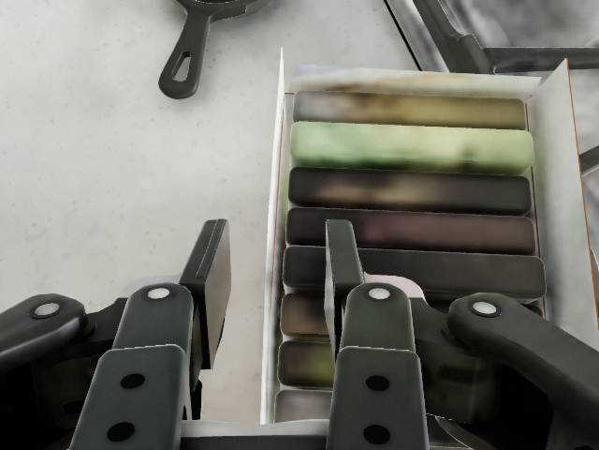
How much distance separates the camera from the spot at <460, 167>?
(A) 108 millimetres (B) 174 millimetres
B
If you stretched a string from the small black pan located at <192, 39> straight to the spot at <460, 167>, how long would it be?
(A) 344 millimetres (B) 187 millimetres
B
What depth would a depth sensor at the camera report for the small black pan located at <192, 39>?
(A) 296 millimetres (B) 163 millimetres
A
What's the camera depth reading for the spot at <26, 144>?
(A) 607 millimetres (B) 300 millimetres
B
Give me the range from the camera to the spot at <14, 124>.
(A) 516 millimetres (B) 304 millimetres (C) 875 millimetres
B
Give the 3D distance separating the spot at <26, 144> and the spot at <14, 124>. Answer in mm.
16 millimetres
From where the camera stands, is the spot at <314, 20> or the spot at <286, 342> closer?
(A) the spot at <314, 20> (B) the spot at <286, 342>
B
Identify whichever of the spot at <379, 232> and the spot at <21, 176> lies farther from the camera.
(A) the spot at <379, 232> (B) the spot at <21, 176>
B
